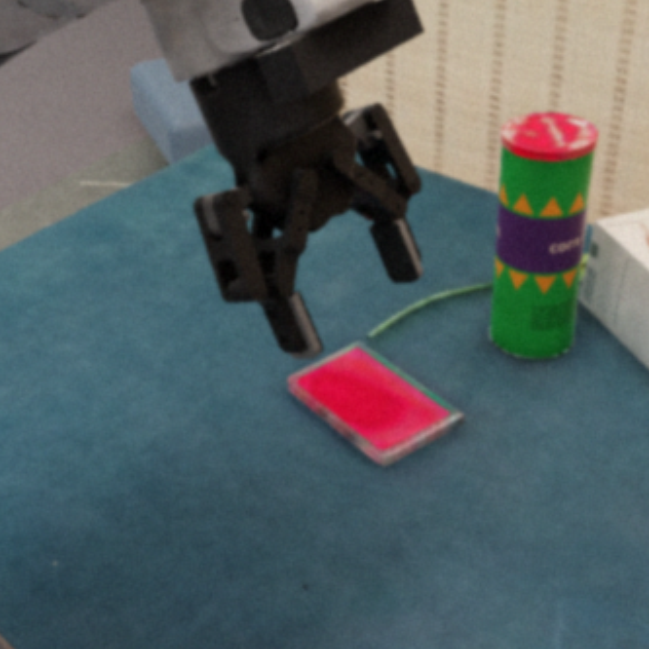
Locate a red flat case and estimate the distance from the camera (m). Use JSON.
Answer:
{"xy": [361, 379], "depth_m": 0.934}

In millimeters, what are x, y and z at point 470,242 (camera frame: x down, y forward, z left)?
(-87, 1130, -149)

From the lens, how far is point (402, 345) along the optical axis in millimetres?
986

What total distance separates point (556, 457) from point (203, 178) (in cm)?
58.4

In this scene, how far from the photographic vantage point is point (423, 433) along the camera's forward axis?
2.874 feet

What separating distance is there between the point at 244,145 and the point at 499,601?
1.238 feet

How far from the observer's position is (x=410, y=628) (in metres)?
0.733

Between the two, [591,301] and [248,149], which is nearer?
[248,149]

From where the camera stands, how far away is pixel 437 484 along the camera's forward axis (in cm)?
84.3

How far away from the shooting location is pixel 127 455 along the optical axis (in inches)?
34.27

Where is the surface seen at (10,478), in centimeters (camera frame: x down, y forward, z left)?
(12.5, 84.9, 25.4)

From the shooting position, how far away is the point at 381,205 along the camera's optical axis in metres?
0.614

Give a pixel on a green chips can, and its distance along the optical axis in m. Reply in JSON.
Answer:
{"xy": [548, 264], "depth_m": 0.907}

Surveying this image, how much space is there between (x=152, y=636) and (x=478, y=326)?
1.428 ft

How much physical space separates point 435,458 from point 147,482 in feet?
0.747

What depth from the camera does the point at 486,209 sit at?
118.5 cm

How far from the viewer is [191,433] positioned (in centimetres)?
89.1

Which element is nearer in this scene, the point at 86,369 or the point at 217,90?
the point at 217,90

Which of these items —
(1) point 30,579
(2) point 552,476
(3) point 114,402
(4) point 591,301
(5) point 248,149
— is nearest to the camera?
(5) point 248,149
